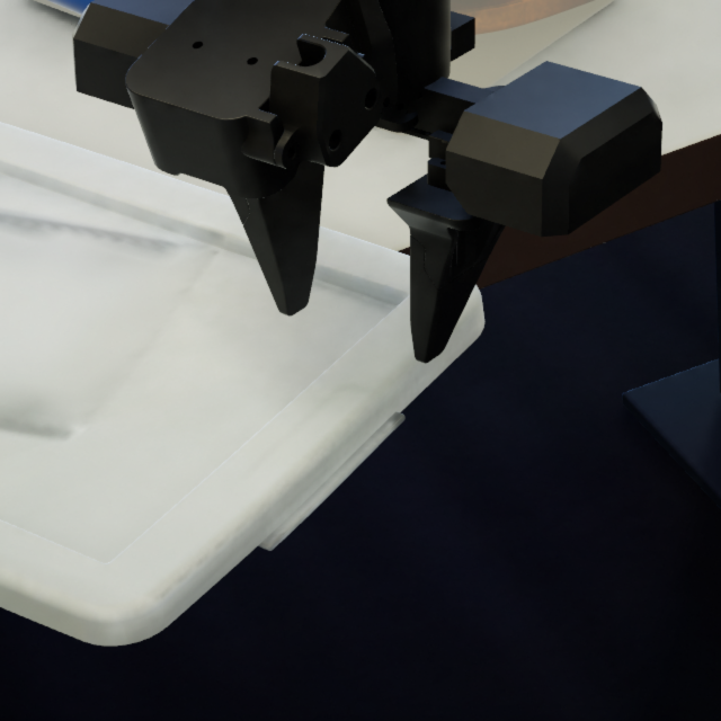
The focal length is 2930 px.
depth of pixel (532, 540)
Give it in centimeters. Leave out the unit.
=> 206.6
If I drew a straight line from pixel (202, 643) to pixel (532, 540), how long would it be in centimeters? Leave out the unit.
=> 24.6
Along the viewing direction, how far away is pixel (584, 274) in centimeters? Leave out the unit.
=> 232.8
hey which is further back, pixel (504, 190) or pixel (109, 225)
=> pixel (109, 225)
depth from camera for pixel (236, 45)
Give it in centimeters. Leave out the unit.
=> 83.5
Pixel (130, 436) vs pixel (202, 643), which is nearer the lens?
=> pixel (130, 436)
